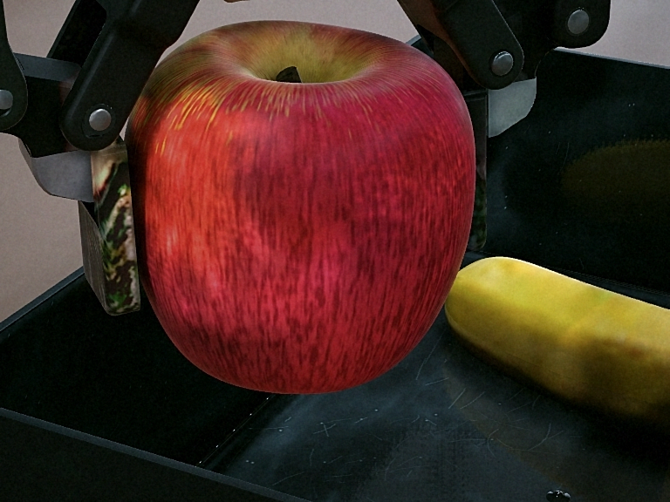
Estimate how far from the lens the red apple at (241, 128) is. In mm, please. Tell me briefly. Somewhere near 317 millimetres.
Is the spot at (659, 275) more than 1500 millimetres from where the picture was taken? no
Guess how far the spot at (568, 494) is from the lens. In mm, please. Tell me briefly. That's 541 millimetres.
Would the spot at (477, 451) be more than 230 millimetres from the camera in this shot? yes
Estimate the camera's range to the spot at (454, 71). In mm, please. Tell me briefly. I'd say 357 millimetres.
